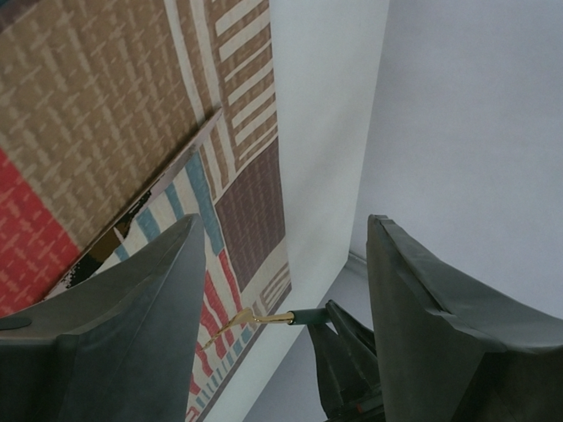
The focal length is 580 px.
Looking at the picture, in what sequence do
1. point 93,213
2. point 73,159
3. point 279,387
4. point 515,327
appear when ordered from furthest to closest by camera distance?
1. point 279,387
2. point 93,213
3. point 73,159
4. point 515,327

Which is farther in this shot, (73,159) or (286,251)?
(286,251)

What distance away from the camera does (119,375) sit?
8.1 cm

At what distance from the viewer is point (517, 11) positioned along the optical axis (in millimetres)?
591

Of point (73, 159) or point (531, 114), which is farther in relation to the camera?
point (531, 114)

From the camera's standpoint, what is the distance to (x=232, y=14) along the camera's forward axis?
34.6 cm

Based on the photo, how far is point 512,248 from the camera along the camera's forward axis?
2.840 feet

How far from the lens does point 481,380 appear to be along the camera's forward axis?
6.4cm

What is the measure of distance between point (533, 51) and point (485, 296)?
603 mm

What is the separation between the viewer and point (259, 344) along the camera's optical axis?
2.603 feet

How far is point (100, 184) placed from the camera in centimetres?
31.4

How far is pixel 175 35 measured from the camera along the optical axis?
311 mm

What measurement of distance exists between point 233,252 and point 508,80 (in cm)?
37.3

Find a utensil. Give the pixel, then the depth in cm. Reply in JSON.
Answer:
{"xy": [315, 318], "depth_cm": 47.1}

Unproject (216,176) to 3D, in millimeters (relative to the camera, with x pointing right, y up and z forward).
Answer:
(-48, 26, 436)

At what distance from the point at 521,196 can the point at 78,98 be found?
2.155ft

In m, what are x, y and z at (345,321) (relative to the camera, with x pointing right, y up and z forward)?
(0.053, -0.093, 0.490)

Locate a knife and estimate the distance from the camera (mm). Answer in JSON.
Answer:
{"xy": [122, 227], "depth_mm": 345}

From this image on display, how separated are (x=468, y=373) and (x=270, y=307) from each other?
27.03 inches
